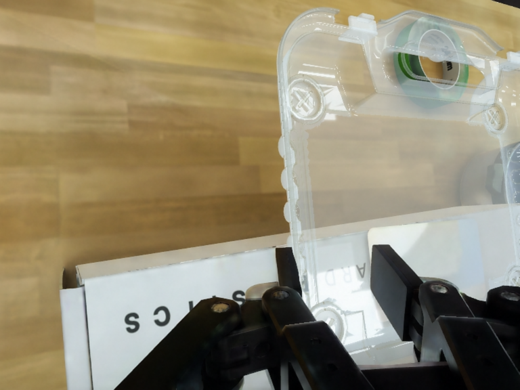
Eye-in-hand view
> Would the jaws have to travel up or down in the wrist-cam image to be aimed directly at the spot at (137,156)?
Nudge it up.
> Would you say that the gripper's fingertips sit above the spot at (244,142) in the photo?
No.
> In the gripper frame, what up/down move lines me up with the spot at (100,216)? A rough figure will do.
In the gripper's frame, the vertical correction needed to align with the spot at (100,216) is 2 cm down.
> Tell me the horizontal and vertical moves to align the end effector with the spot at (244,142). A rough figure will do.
Adjust 4 cm to the left and 2 cm up.
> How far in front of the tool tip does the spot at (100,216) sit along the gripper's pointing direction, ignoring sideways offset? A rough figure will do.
14 cm from the fingertips.
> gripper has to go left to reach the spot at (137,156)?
Yes.
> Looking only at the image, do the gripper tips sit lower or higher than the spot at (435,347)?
The gripper tips are higher in the image.
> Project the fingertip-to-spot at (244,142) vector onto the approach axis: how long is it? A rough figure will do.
That'd be 21 cm.
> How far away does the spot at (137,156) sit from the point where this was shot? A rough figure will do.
I'd say 32 cm.
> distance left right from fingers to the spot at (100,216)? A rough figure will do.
About 15 cm to the left.
